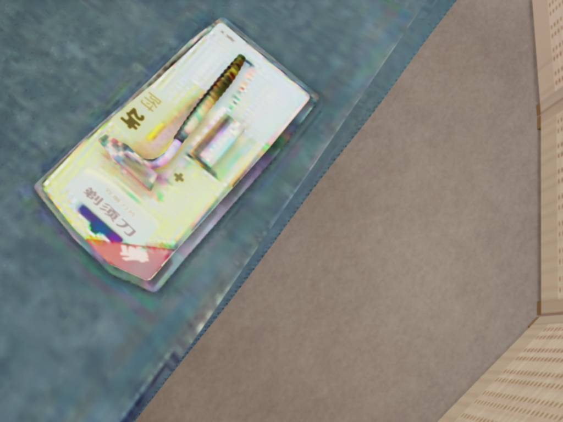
Operator: is the yellow blister package at [178, 191] over 8cm wide
Robot: Yes
Operator: Could you tell me how long the yellow blister package at [178, 191] is in the real world?
Robot: Approx. 19.7cm
